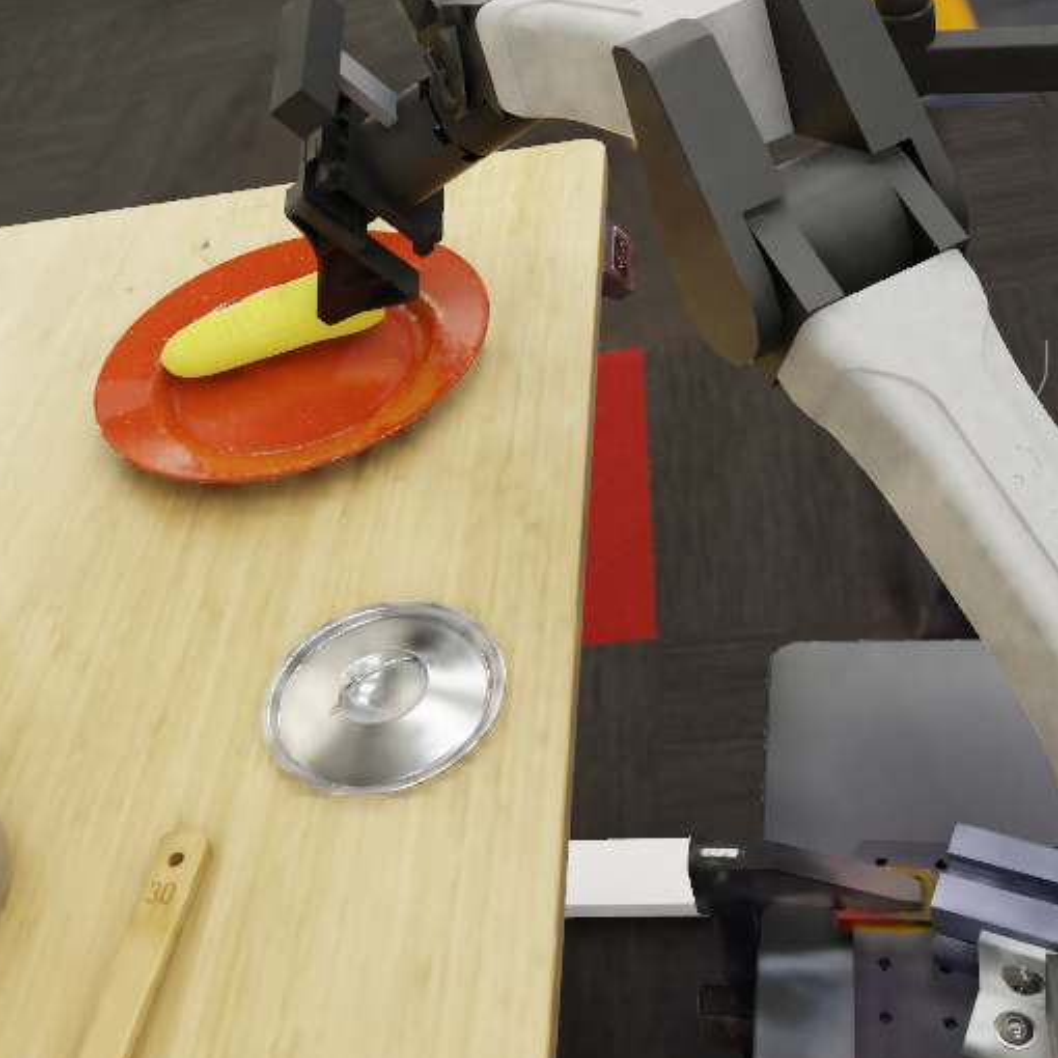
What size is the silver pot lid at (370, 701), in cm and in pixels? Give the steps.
Physical size ~ 12.1 cm
Opposite edges: (263, 737), (503, 657)
Size in the image = sqrt((503 - 263)**2 + (737 - 657)**2) = 253 px
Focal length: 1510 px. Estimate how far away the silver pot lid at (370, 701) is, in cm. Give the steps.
Distance = focal length * physical size / size in the image = 1510 * 12.1 / 253 = 72.2 cm
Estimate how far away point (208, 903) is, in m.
0.665
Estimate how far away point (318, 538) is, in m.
0.837
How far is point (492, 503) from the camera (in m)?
0.823
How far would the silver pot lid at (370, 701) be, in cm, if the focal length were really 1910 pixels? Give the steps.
Distance = focal length * physical size / size in the image = 1910 * 12.1 / 253 = 91.3 cm
